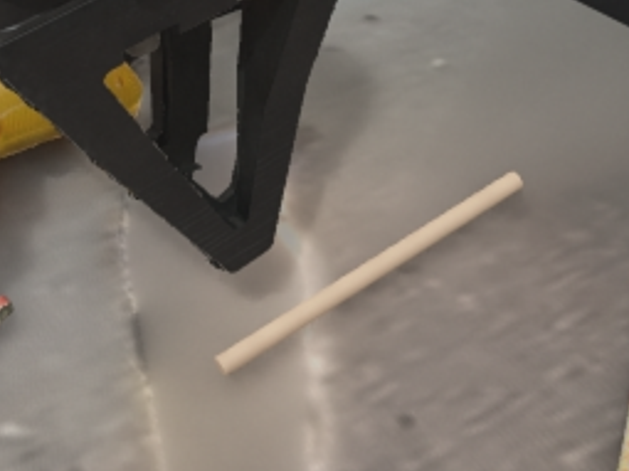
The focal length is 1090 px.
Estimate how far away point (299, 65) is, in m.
0.20
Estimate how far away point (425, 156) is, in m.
0.30
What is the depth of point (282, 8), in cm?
18.7
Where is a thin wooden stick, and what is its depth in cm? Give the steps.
Pixel: (383, 262)
Endpoints: (219, 367), (520, 178)
Apparent size = √((520 − 219)² + (367 − 178)²) = 355 px
Actual size ≈ 8.9 cm
Distance from the camera = focal length × actual size / apparent size = 1090 × 8.9 / 355 = 27.3 cm
